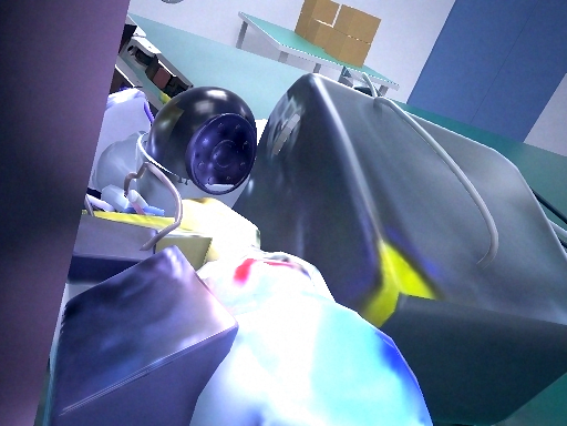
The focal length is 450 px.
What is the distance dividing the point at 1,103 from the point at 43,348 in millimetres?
72

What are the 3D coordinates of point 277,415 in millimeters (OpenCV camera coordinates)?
(-2, 78, 172)

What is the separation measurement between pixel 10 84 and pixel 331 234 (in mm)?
240

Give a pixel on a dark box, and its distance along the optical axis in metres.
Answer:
(181, 338), 0.179 metres

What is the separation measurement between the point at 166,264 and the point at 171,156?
0.162 m

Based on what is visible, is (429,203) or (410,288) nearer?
(410,288)

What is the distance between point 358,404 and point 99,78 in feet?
0.505

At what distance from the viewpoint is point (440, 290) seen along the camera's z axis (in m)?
0.260

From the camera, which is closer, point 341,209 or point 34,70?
point 34,70

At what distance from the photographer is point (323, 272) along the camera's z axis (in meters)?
0.302

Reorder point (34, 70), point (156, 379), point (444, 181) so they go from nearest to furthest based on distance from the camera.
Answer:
1. point (34, 70)
2. point (156, 379)
3. point (444, 181)

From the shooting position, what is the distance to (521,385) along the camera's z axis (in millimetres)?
317

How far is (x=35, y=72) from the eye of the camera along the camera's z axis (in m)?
0.088

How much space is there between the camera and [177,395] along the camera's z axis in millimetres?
186

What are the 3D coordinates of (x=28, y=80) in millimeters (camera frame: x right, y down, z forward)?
(-51, -26, 88)

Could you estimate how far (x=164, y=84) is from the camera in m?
0.707

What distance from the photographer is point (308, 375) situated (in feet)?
0.603

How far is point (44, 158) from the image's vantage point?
0.320 feet
